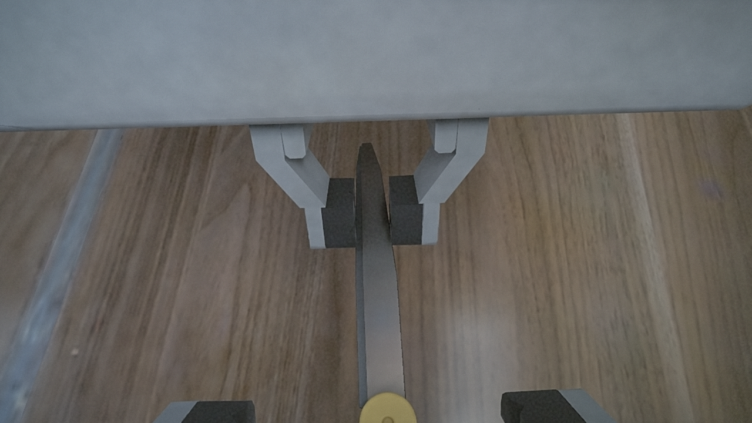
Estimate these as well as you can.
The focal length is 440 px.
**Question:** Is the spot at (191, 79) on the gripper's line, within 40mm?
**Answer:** No.

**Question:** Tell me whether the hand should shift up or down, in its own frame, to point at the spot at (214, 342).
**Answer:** down

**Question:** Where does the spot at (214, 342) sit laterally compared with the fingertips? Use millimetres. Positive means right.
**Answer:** -89

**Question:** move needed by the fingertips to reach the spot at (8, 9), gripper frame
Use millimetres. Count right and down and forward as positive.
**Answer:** (-76, -83, +10)

